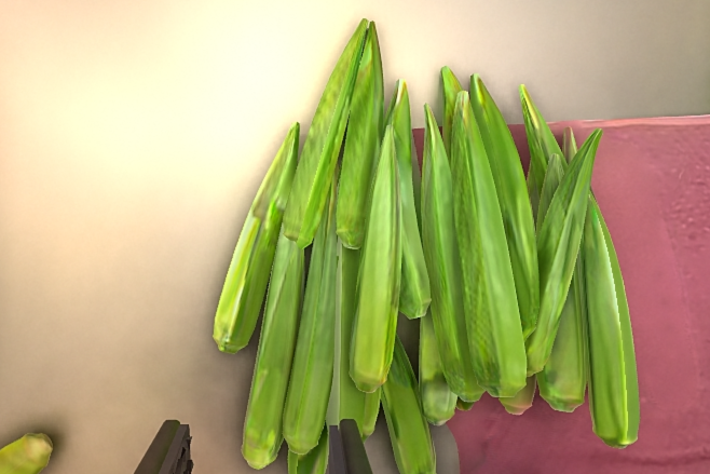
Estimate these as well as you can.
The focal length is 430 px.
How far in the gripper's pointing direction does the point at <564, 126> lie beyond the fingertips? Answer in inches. 7.8 inches
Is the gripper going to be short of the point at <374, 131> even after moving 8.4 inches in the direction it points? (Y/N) N
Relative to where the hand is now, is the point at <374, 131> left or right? right
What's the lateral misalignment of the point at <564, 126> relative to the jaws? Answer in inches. 7.4 inches to the right
